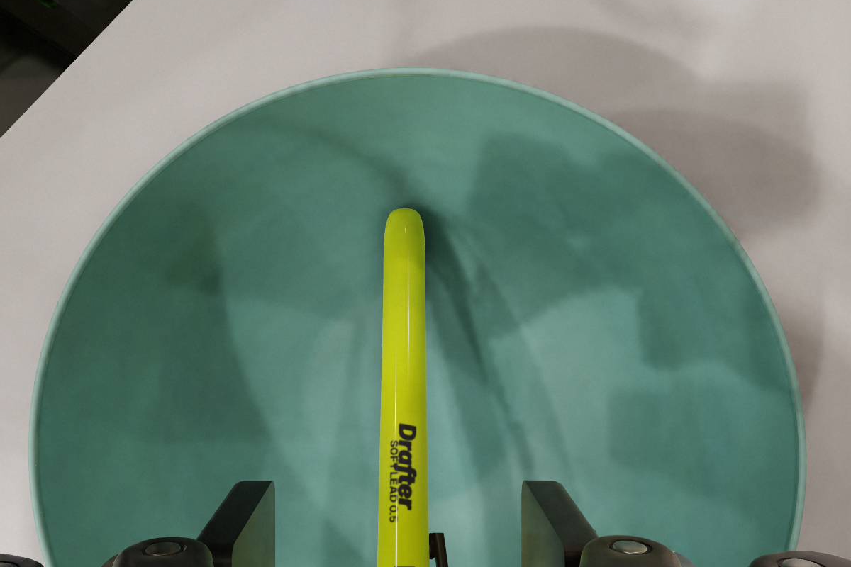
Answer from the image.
Please say if the point at (217,251) is on the left or right of the tool. Answer: Left.
Please say if the point at (781,513) is on the left or right of the tool. Answer: Right.
how far from the yellow green pencil are the gripper tips right now Answer: About 0.081 metres.
What forward advance puts the fingertips level with the point at (217,251)? Answer: About 0.069 metres.
What advance is still needed to bring the fingertips level with the point at (781,513)? Answer: About 0.029 metres.
